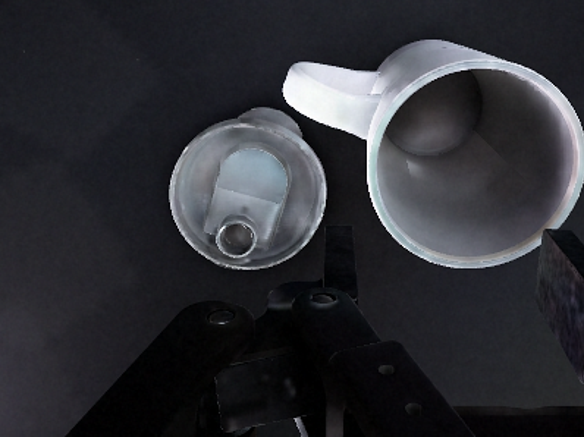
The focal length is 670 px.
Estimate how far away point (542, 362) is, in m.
0.434
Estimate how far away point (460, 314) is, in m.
0.421
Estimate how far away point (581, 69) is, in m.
0.374
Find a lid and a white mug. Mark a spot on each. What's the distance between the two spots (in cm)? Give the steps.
Lid: at (222, 207), depth: about 38.1 cm
White mug: at (439, 110), depth: about 37.5 cm
Gap in the image plane: about 13.5 cm
Depth gap = 38.1 - 37.5 = 0.6 cm
Straight-line distance = sqrt(gap in the image plane^2 + depth gap^2) = sqrt(13.5^2 + 0.6^2) = 13.5 cm
